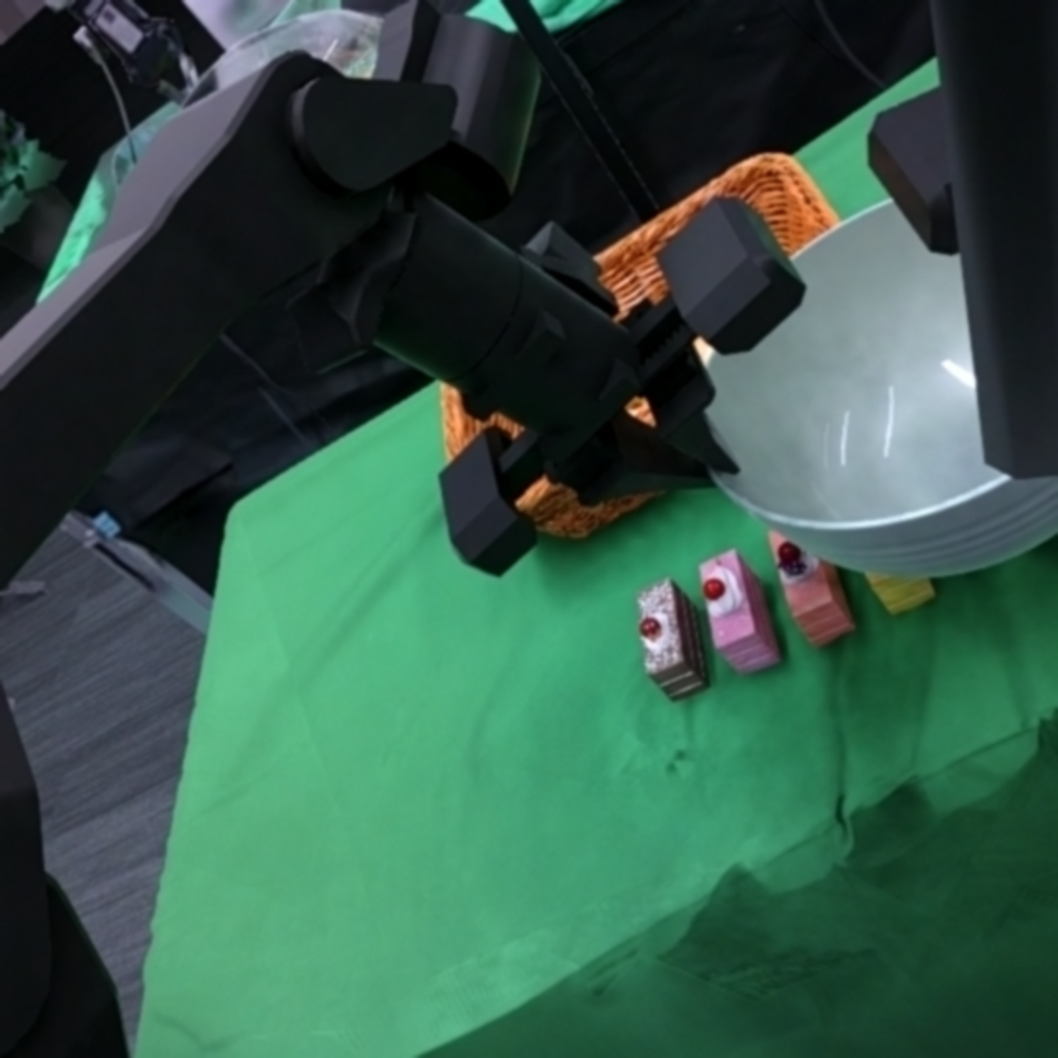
Input: Estimate the actual length of the pink striped cake at pixel 728,577.
Output: Roughly 6.9 cm
Input: The brown striped cake at pixel 678,632 is how far from the camera?
Output: Roughly 63.0 cm
Input: What is the true length of the brown striped cake at pixel 678,632, not its size in pixels?
Output: Roughly 7.1 cm
